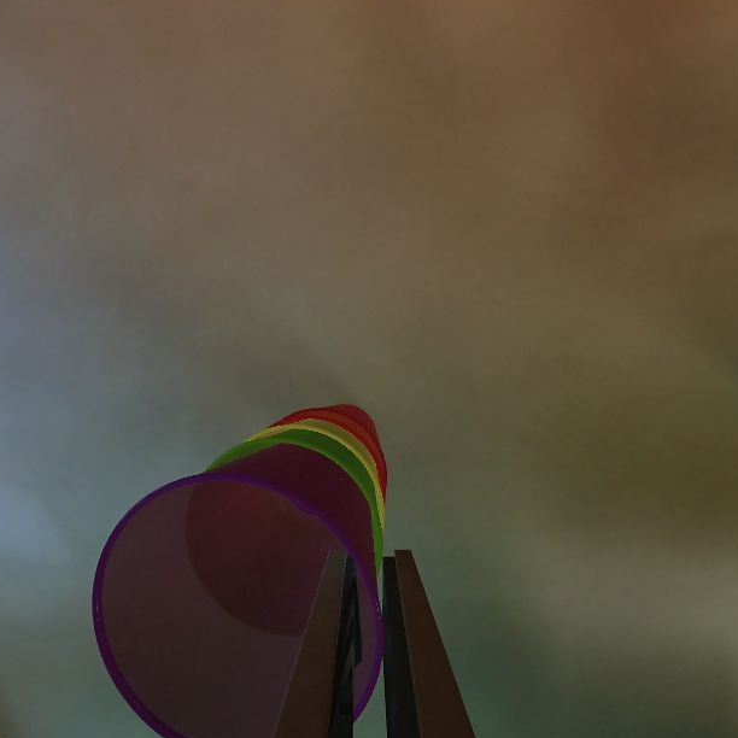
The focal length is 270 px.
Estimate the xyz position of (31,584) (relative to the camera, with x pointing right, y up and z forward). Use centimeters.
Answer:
(-34.3, -22.0, 26.4)

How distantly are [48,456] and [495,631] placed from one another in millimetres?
443

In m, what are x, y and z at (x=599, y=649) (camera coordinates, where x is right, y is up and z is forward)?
(0.189, -0.230, 0.217)

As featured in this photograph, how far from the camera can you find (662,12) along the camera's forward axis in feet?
0.655

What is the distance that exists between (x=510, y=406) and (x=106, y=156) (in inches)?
16.18

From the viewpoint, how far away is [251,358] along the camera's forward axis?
0.772ft

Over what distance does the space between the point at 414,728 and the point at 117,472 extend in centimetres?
33.1

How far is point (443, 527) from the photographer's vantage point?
0.225 m

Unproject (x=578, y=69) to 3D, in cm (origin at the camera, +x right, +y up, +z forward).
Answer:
(15.3, 21.9, 20.5)

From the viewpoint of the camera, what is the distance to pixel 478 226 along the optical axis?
215 mm

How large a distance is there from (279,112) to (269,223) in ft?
0.291

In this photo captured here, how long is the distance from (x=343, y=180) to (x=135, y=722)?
0.554 m

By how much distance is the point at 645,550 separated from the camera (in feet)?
0.694

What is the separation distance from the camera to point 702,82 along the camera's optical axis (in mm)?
199

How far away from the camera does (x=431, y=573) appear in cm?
22.7

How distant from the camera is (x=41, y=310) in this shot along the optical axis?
0.827 feet

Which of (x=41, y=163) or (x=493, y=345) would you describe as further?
(x=41, y=163)

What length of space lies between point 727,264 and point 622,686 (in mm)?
340

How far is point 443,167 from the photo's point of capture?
21.6cm

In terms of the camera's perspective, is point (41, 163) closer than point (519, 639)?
No

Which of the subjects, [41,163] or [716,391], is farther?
[41,163]
